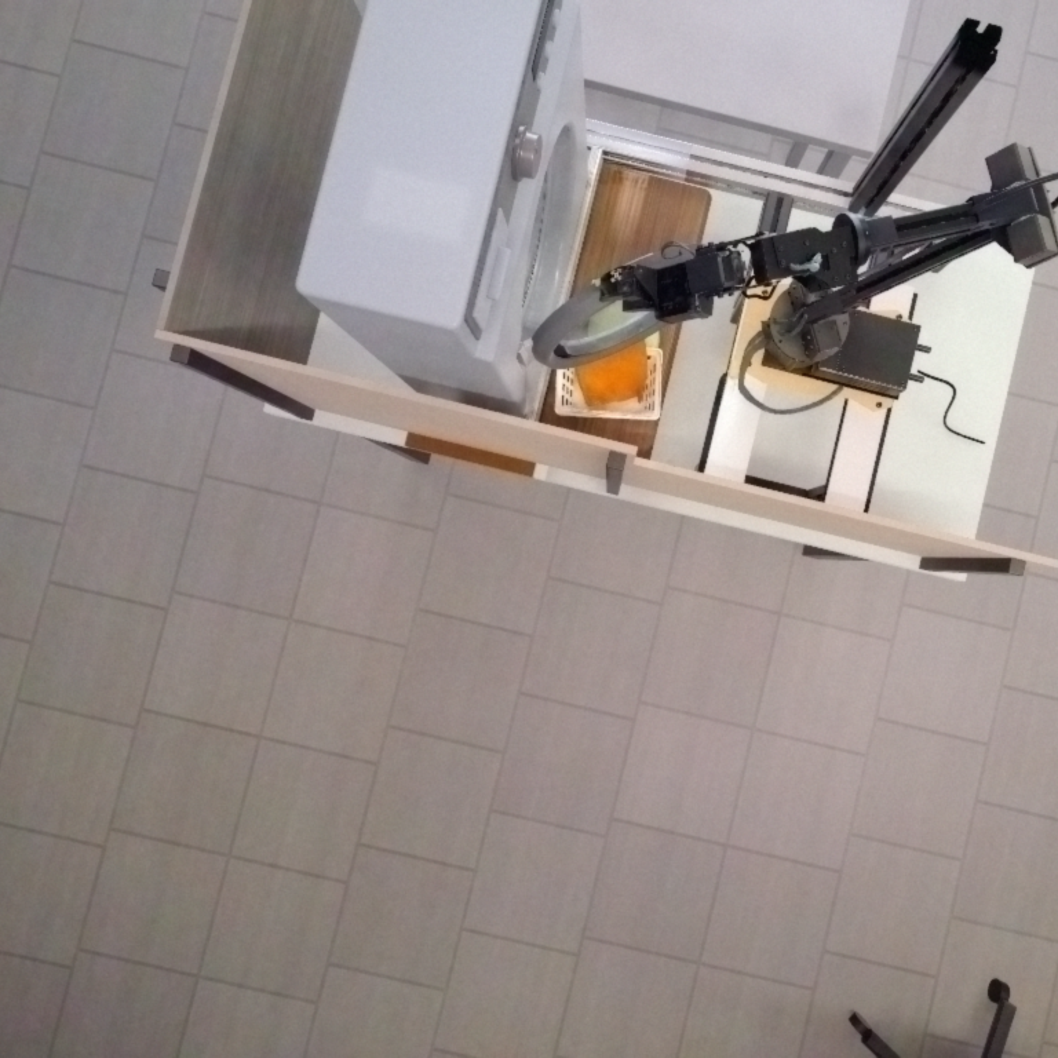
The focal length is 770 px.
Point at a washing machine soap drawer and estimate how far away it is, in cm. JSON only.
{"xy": [485, 289], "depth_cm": 69.7}
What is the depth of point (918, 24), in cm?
207.1
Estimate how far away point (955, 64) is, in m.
0.783
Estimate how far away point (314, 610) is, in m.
1.968
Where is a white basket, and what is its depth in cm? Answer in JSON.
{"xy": [613, 408], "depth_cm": 113.6}
